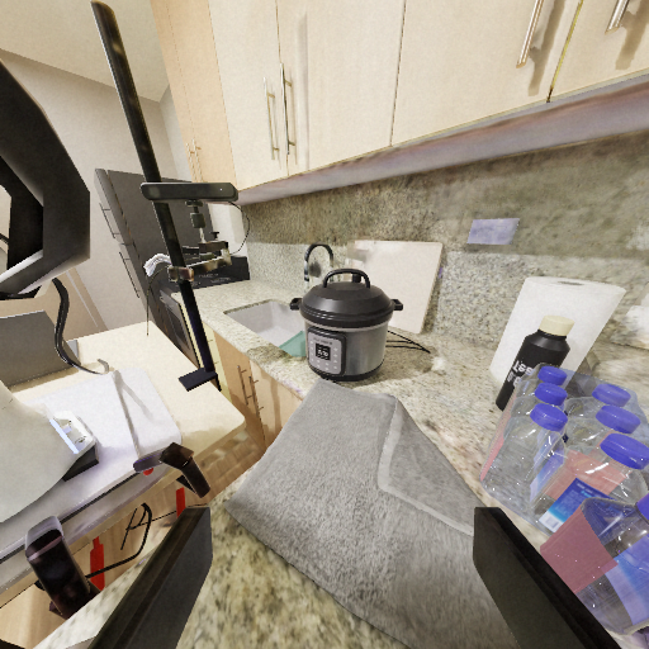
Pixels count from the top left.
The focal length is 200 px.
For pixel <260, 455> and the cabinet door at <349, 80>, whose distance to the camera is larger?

pixel <260, 455>

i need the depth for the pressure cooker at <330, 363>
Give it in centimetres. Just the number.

52.9

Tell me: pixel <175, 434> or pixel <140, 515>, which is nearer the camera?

pixel <175, 434>

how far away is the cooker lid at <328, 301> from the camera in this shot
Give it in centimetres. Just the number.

49.8

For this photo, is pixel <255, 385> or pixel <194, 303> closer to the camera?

pixel <194, 303>

